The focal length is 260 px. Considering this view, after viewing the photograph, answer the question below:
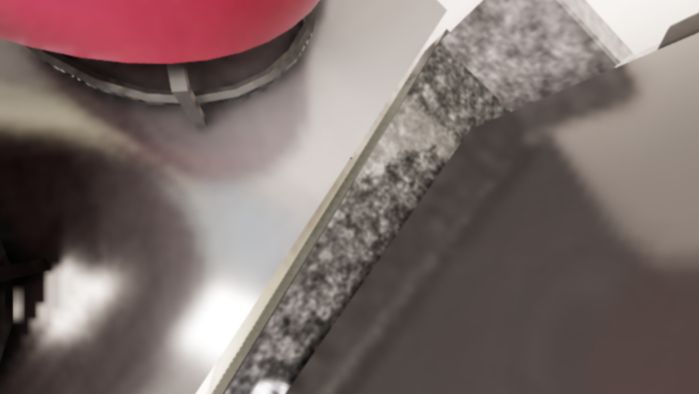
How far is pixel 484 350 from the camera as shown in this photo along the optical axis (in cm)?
8.1

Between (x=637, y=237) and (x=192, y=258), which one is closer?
(x=637, y=237)

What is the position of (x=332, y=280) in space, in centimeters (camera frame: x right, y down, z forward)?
(-1.3, 5.9, 18.4)

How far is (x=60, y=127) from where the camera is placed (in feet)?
0.431

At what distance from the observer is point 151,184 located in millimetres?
143

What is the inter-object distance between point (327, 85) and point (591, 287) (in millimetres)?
169

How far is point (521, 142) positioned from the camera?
0.143 metres

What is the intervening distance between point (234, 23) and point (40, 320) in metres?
0.164

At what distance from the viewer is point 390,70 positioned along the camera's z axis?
19.9 cm

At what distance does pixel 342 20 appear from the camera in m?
0.189

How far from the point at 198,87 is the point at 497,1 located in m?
0.204

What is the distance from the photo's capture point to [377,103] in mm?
193

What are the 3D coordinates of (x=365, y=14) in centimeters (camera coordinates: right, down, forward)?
(1.1, -13.3, 19.6)

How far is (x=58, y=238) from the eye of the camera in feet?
0.418

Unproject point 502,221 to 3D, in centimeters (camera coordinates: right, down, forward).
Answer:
(6.4, 1.1, 11.3)

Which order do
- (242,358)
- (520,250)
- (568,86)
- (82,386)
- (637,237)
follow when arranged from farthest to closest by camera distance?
1. (568,86)
2. (242,358)
3. (82,386)
4. (520,250)
5. (637,237)

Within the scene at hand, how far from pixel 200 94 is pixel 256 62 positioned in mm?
42

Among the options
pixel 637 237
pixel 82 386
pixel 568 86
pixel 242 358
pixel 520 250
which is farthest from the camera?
pixel 568 86

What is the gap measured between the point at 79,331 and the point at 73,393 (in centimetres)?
2.9

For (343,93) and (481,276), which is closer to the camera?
(481,276)

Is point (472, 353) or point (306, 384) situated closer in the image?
point (472, 353)

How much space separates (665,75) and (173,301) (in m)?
0.239

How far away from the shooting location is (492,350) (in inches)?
3.11
